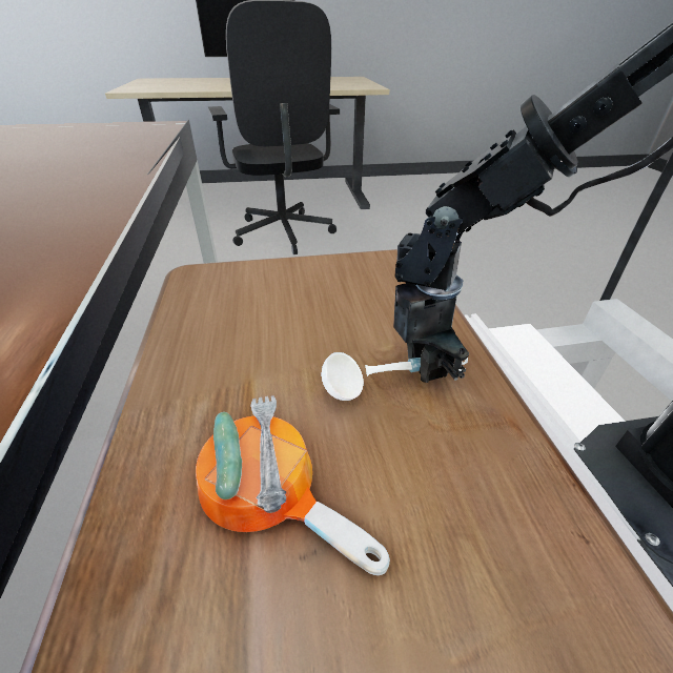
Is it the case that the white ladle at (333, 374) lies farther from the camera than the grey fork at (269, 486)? Yes
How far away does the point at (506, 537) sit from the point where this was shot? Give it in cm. 28.5 centimeters
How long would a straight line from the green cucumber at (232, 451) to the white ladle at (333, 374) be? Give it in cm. 12.8 centimeters
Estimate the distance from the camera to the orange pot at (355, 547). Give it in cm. 26.7 centimeters
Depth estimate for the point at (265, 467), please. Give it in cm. 29.1 centimeters
